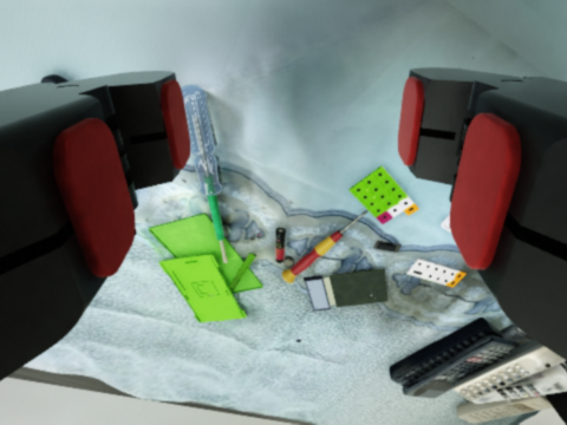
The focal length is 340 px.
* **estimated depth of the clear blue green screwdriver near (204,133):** 27.9 centimeters
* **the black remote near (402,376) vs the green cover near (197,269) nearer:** the green cover
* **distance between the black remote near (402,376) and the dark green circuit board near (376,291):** 17.2 centimeters
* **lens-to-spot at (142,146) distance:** 13.0 centimeters
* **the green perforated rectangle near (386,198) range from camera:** 32.7 centimeters
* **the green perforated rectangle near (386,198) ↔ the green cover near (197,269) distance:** 21.9 centimeters
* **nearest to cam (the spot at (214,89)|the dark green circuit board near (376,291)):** the spot at (214,89)
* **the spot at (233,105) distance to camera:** 28.4 centimeters
